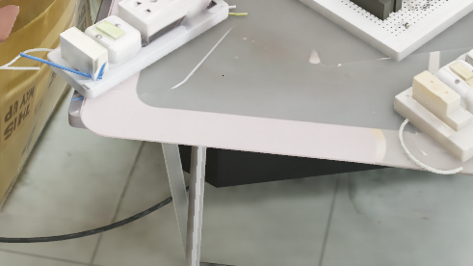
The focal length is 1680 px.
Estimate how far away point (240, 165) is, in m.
2.315
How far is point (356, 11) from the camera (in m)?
1.822
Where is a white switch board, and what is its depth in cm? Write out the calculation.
Pixel: (177, 0)
Edges: (117, 4), (149, 64)
Size in pixels = √((149 − 117)² + (64 − 4)²) = 68 px
Real size ≈ 7.4 cm
Distance = focal length × real size ÷ size in pixels = 1680 × 7.4 ÷ 68 = 182.8 cm
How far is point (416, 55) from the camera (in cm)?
178.5
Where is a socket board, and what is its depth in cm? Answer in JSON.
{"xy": [440, 112], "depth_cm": 167.7}
